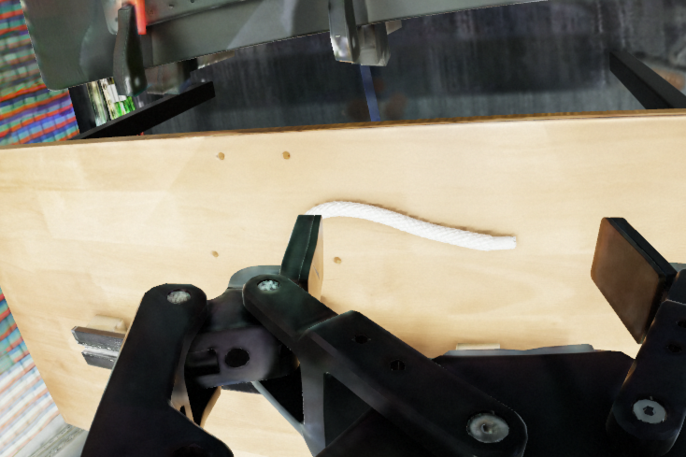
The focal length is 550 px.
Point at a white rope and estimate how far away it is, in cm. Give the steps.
Position in the image: (404, 221)
Endpoints: (316, 205), (515, 246)
Apparent span = √((515 − 316)² + (246 − 205)²) = 203 px
Actual span ≈ 20.9 cm
Depth = focal length × actual span ÷ apparent span = 550 × 20.9 ÷ 203 = 56.6 cm
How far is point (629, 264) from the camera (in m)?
0.133
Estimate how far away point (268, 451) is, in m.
0.764
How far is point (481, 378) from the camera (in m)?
0.086
